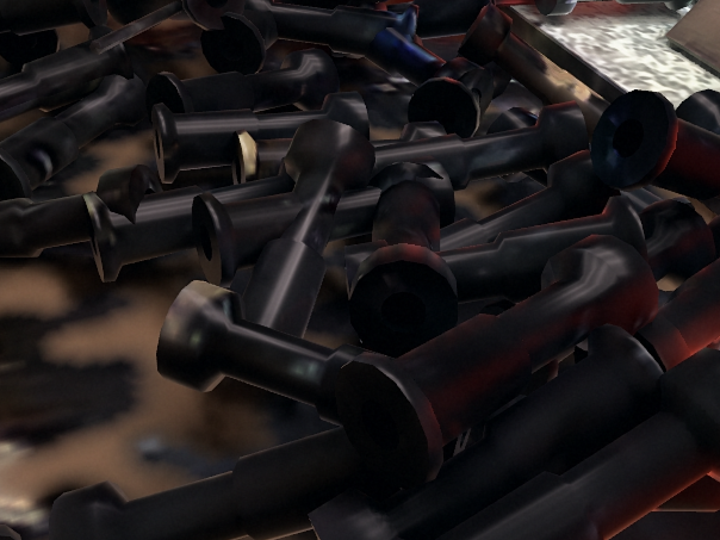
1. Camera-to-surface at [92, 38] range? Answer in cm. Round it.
34 cm
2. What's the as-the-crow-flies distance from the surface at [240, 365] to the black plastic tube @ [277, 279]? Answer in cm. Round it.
3 cm
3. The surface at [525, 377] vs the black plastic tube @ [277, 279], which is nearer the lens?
the surface at [525, 377]
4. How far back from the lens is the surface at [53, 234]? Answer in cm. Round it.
27 cm
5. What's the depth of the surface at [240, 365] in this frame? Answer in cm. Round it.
21 cm
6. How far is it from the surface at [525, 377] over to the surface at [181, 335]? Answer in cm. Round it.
8 cm
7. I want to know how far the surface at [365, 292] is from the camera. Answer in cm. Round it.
21 cm
